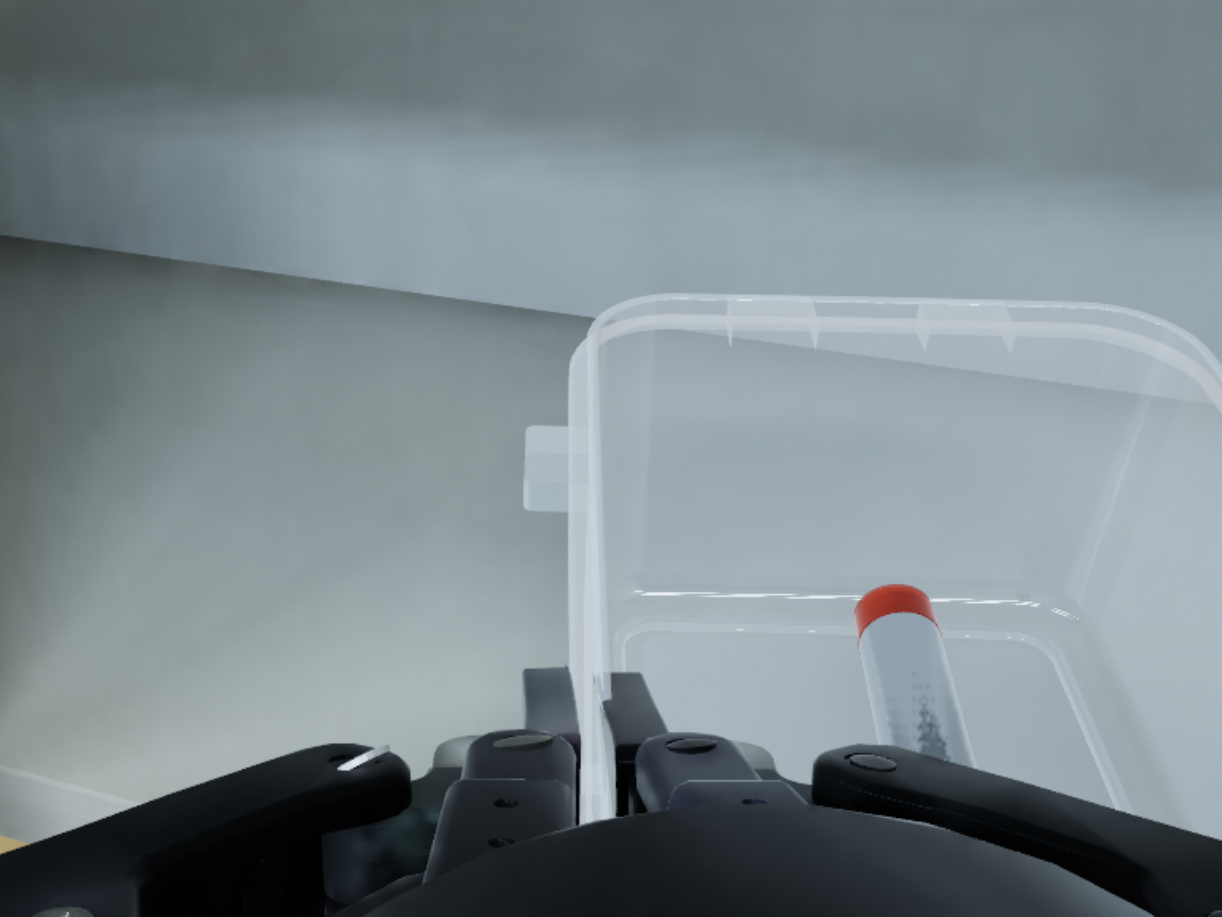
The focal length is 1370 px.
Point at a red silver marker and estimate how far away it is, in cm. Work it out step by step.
Pixel: (909, 699)
Opposite edges: (868, 693), (949, 671)
Apparent size = √((949 - 868)² + (693 - 671)²) = 84 px
Real size ≈ 1.6 cm
Distance = focal length · real size / apparent size = 1370 · 1.6 / 84 = 26.1 cm
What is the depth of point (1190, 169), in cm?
43.1
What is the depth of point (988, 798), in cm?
13.4
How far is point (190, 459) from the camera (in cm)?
42.9
